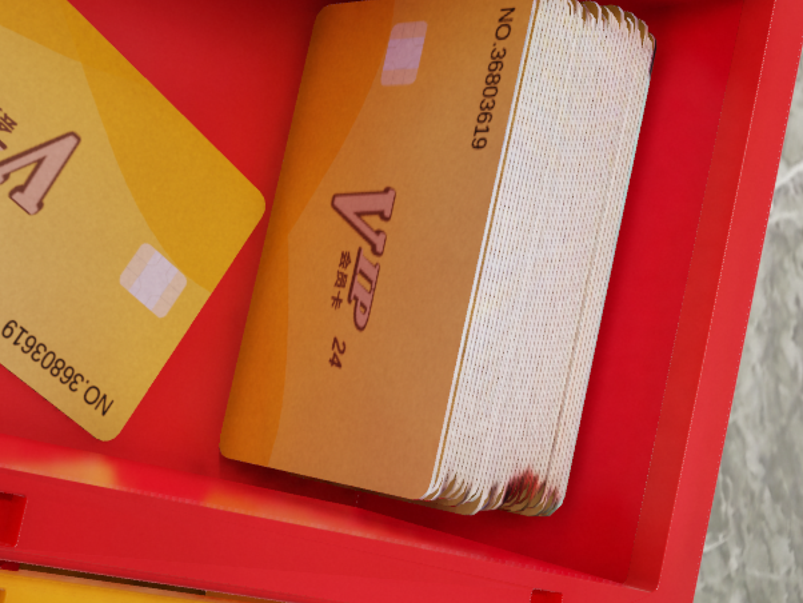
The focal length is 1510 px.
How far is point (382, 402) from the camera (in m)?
0.247
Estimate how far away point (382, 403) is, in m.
0.247
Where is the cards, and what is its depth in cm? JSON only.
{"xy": [590, 283], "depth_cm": 25.6}
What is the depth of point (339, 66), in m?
0.274
